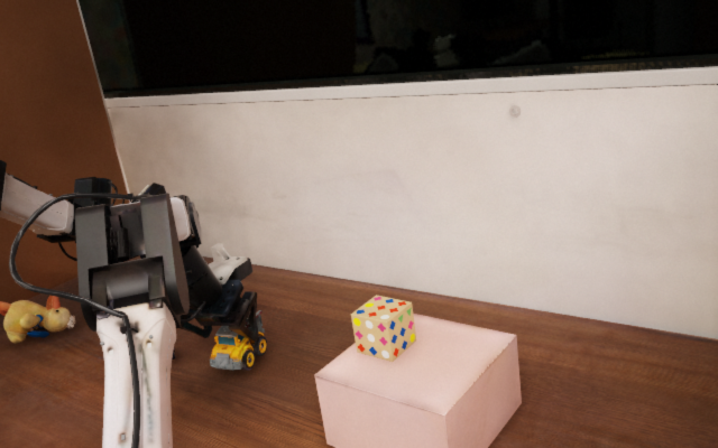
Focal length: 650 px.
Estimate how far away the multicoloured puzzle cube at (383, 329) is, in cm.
83.7
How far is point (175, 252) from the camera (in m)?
0.642
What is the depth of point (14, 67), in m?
1.285
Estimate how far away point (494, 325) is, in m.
1.047
